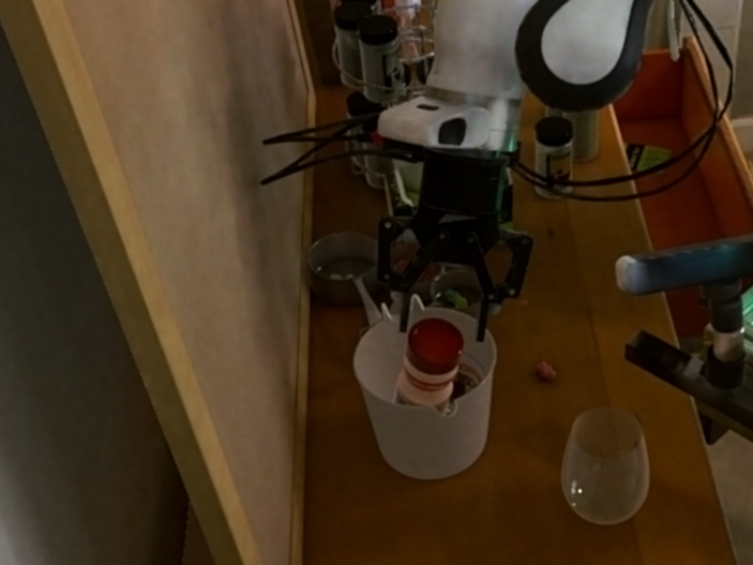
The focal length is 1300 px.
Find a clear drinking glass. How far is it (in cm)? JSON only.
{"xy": [587, 475], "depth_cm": 113.7}
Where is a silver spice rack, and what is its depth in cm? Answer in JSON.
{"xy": [433, 15], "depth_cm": 150.5}
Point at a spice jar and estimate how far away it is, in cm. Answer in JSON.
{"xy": [377, 71], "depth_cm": 144.8}
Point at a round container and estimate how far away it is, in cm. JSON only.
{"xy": [363, 250], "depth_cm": 148.5}
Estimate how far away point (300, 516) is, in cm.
120.5
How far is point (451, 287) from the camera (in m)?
1.444
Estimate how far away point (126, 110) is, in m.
0.794
